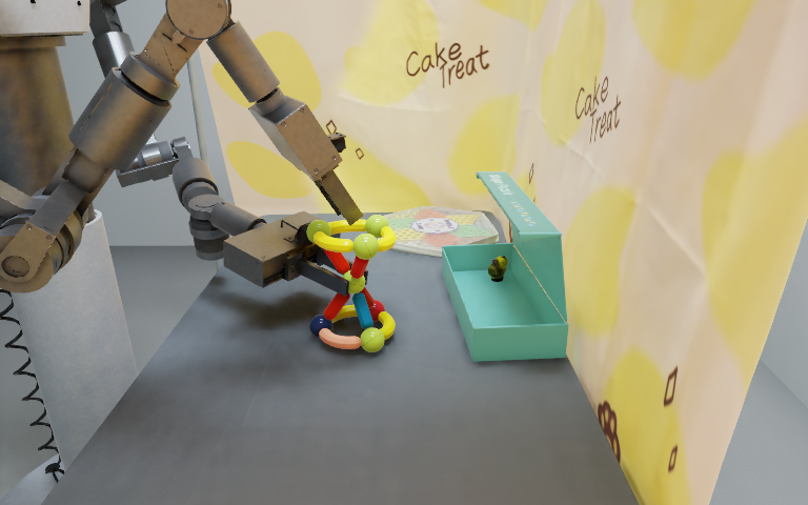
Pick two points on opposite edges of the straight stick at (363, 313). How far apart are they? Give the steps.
Real size ~ 5.1 cm
Edges: (357, 293), (368, 328)
Size in the image = sqrt((368 - 357)**2 + (328 - 293)**2) = 37 px
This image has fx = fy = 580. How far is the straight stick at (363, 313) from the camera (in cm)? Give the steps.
Distance from the camera = focal length * real size / size in the image = 580 * 5.1 / 37 = 79.9 cm
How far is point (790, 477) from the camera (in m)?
1.578
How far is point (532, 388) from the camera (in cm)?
72.6
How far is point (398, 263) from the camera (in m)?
1.113
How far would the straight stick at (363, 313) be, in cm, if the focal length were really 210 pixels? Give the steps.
Distance from the camera = focal length * real size / size in the image = 210 * 5.1 / 37 = 28.9 cm
